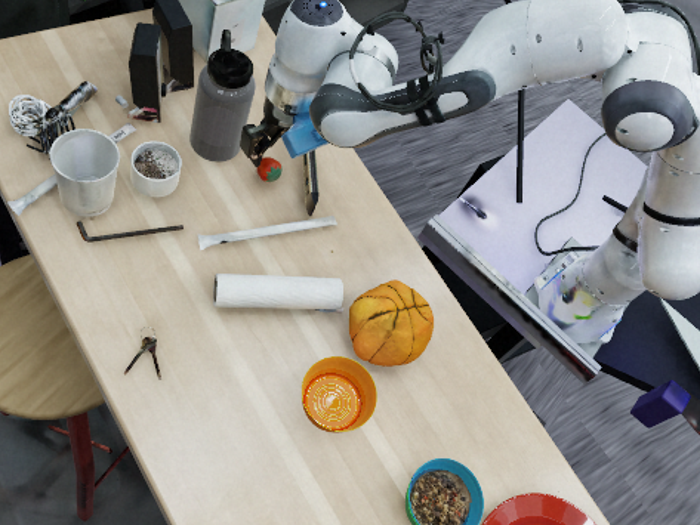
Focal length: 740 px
Could you tell me how far apart the white roll at column 321, row 293 and the stool at column 25, row 339 really are? Round it.
~2 ft

Tell me the distance from the camera to the orange ball at column 398, row 315. Round it.
~4 ft

Of the spot at pixel column 552, row 411 and the stool at column 25, row 339, which has the smaller depth?
The stool at column 25, row 339

If you measured from the camera, would the spot at pixel column 49, row 360 or the white roll at column 321, row 293 be closer?
The white roll at column 321, row 293

What's the camera depth reading for the white cup at column 76, row 175? Round it.
~4 ft

Depth to the spot at pixel column 415, row 192, please. Round it.
~9 ft

quick check: the spot at pixel column 99, row 481 or the spot at pixel column 27, row 379 closer to cam?
The spot at pixel column 27, row 379

the depth at the spot at pixel column 503, row 215? Round it.
~5 ft

